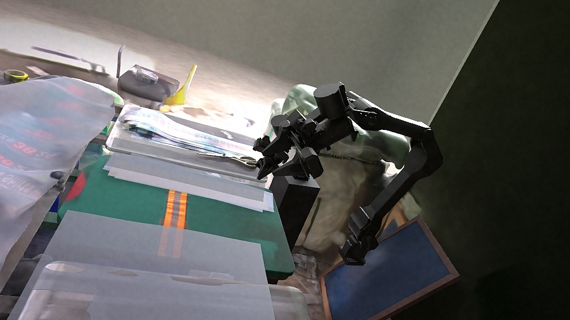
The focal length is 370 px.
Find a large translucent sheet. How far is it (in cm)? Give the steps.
Position in the image: (103, 236)
Opposite edges: (37, 265), (263, 265)
Size in the image = 263 - 37 = 226 px
Physical size ≈ 48.4 cm
Depth = focal length × physical size / size in the image = 370 × 48.4 / 226 = 79.2 cm
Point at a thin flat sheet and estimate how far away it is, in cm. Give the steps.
Position in the image: (176, 171)
Opposite edges: (109, 151), (264, 187)
Size in the image = √((264 - 109)² + (187 - 151)²) = 159 px
Physical size ≈ 48.1 cm
Depth = focal length × physical size / size in the image = 370 × 48.1 / 159 = 111.9 cm
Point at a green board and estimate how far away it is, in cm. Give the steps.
Position in the image: (103, 189)
Opposite edges: (71, 187), (286, 238)
Size in the image = √((286 - 71)² + (238 - 187)²) = 221 px
Physical size ≈ 58.9 cm
Depth = focal length × physical size / size in the image = 370 × 58.9 / 221 = 98.6 cm
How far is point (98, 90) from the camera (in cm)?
136.4
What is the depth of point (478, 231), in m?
1.703
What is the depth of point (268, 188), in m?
2.391
